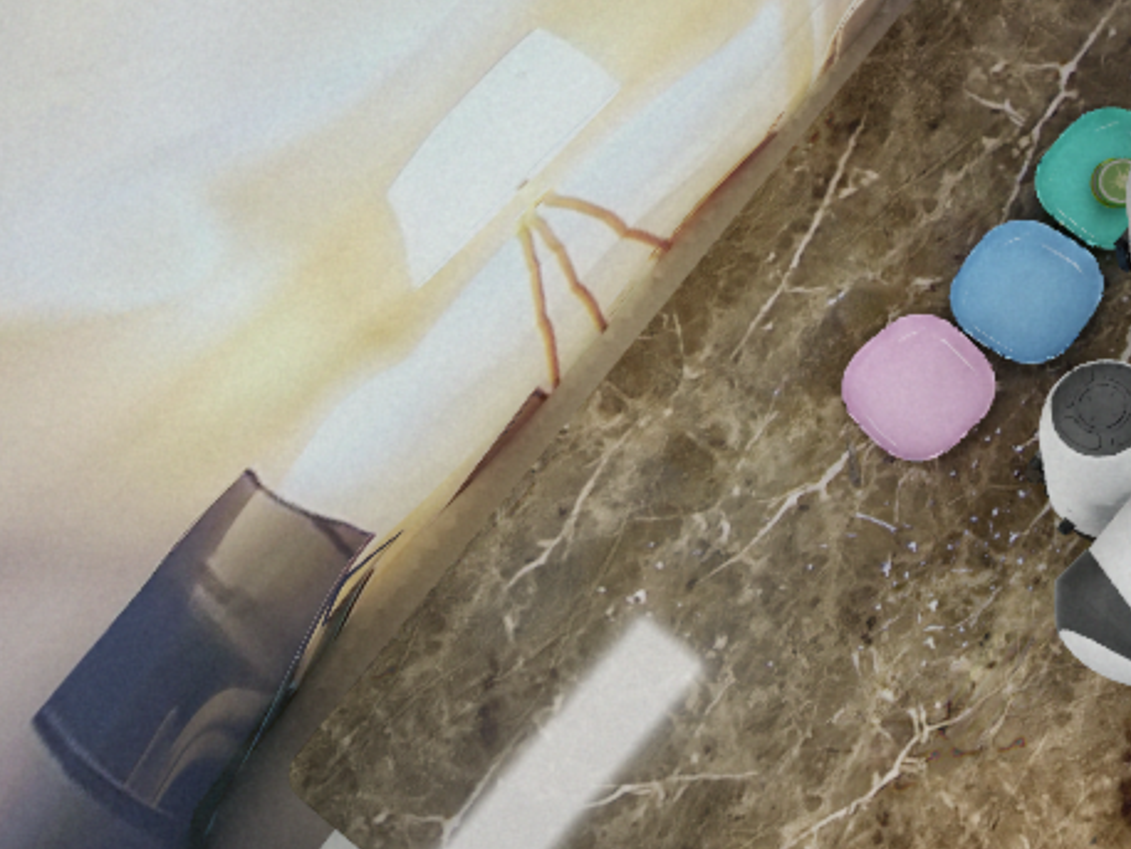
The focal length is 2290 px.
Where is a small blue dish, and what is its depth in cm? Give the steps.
Position in the image: (1010, 310)
Edges: (970, 253), (1083, 329)
Apparent span = sqrt((1083 - 970)^2 + (329 - 253)^2) = 136 px
True span ≈ 13.2 cm
Distance = focal length * true span / apparent span = 2290 * 13.2 / 136 = 222.3 cm
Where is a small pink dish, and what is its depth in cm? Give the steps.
Position in the image: (941, 370)
Edges: (871, 339), (967, 435)
Apparent span = sqrt((967 - 871)^2 + (435 - 339)^2) = 136 px
True span ≈ 13.2 cm
Distance = focal length * true span / apparent span = 2290 * 13.2 / 136 = 222.3 cm
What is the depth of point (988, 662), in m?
2.12
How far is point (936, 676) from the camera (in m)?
2.12
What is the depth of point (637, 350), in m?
2.26
